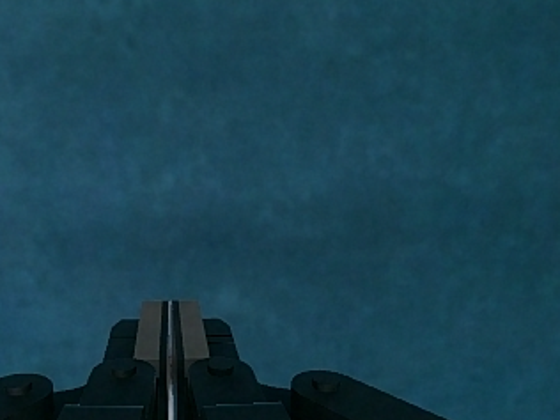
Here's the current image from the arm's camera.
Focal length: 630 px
What distance is the spot at pixel (114, 419) from the camera at?
It's about 86 mm away.
What's the distance from my viewpoint to the spot at pixel (202, 419)?
I'd say 93 mm.
If I'm looking through this camera, how far away is the spot at pixel (110, 403)?
Looks like 100 mm.
Camera distance of the spot at pixel (202, 344)?
Roughly 128 mm.
How far away does the spot at pixel (197, 380) sit from the point where this was shot?
Around 110 mm.
Answer this for the image: the spot at pixel (128, 326) closer to the camera than the spot at pixel (236, 369)? Write 1 for yes and 0 for no.
0
I'm wondering how far the spot at pixel (114, 419) is from the spot at pixel (236, 369).
I'd say 33 mm.
